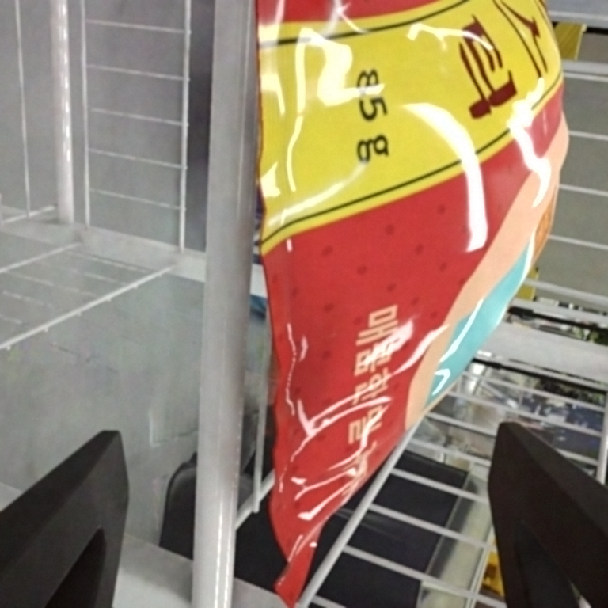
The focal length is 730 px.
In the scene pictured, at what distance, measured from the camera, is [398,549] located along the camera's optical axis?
1705 millimetres

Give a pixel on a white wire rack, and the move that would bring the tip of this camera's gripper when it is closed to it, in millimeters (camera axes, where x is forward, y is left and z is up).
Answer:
[162, 583], offset (87, 40, -53)

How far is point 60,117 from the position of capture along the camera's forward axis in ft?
1.556

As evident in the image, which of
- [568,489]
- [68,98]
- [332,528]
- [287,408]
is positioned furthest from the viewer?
[332,528]

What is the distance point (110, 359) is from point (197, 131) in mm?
569

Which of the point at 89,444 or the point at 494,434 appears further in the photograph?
the point at 494,434

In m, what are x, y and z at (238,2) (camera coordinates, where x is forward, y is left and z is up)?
(0.134, 0.012, 0.056)

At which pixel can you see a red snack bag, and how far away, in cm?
(392, 229), 13.6 cm

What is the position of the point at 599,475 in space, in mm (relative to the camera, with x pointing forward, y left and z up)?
(283, -115, -67)

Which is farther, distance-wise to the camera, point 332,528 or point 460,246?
point 332,528

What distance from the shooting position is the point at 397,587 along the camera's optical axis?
5.363ft

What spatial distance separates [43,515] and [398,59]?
3.76 inches

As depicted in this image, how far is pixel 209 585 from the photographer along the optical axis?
185mm

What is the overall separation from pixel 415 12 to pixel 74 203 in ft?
4.365

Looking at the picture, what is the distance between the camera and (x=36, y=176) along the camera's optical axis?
1277 millimetres

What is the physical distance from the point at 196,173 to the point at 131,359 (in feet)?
1.542

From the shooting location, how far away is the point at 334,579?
1.725 m

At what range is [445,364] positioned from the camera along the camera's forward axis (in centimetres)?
17.8

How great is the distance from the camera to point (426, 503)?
191.2 cm
